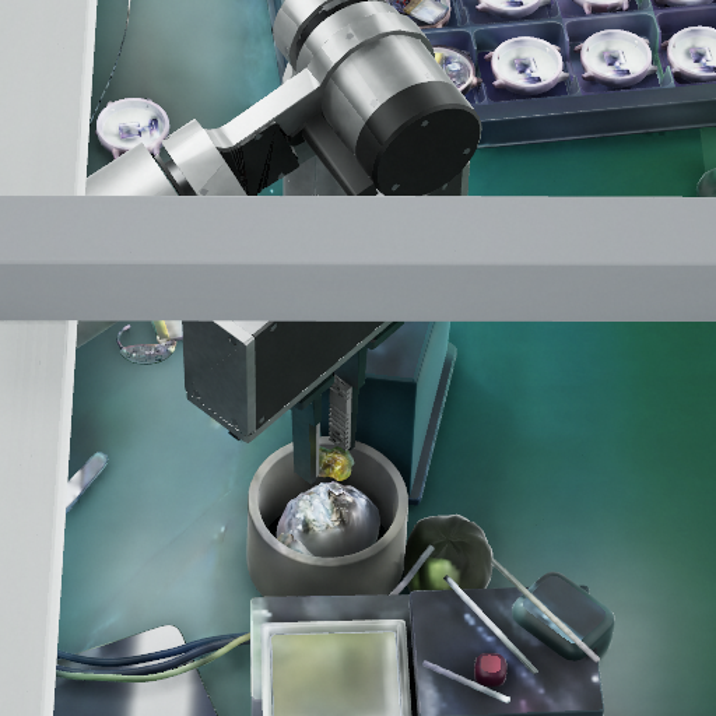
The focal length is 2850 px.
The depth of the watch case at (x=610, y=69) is 1.82 meters.
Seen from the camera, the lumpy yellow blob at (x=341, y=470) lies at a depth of 1.51 meters.
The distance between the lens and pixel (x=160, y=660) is 1.52 meters.
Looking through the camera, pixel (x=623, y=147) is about 1.78 meters away.
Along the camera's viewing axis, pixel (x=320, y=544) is 1.54 meters out.
